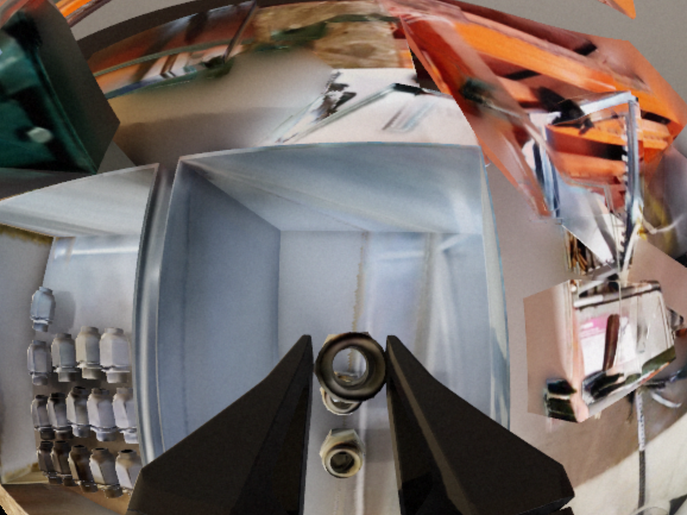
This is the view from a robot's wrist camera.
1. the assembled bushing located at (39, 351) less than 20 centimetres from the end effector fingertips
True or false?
False.
